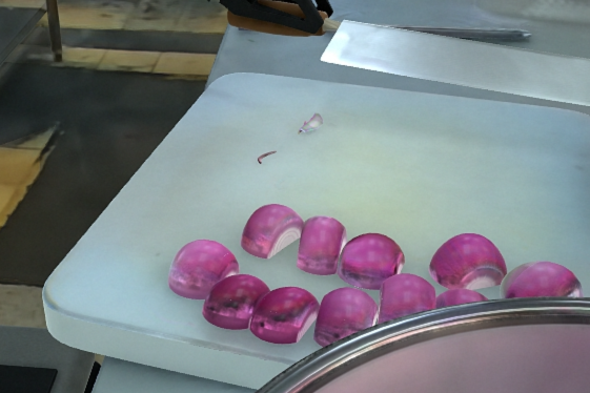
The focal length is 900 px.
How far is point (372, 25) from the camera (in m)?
0.800
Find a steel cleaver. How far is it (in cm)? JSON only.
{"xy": [475, 58], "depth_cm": 75.3}
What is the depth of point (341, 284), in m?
0.581
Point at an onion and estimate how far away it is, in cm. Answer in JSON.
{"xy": [483, 257], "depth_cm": 56.7}
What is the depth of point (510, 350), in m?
0.400
